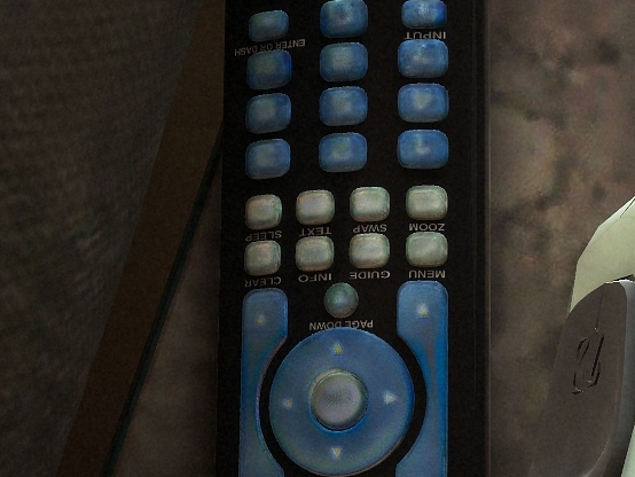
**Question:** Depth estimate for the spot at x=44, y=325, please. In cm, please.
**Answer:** About 42.0 centimeters.

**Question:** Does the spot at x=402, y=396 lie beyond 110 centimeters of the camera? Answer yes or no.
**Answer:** No.

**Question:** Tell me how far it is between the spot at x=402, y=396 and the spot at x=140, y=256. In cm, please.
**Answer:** That's roughly 60.9 centimeters.

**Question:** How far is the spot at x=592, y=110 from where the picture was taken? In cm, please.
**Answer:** Estimated at 49.9 centimeters.

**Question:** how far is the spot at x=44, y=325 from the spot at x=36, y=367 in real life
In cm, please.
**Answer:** Somewhere around 0.7 centimeters.

